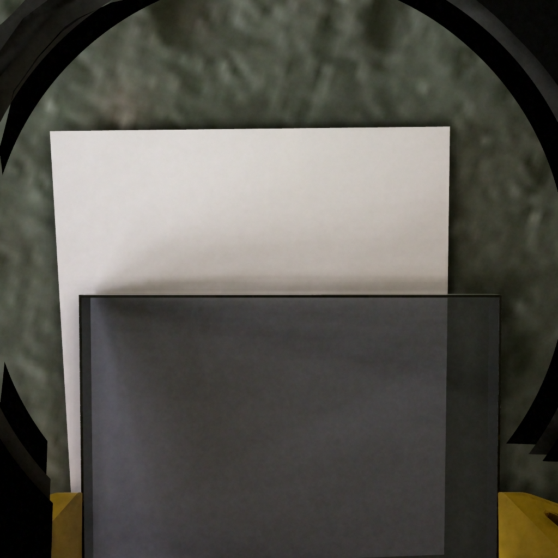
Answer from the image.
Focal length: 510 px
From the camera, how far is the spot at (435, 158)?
10.4 centimeters
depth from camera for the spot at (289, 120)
10.6 centimeters
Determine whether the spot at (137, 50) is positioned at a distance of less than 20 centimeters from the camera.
yes
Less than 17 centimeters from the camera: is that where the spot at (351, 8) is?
yes
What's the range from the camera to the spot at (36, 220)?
10.6 centimeters
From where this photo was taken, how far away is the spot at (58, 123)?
10.4 centimeters
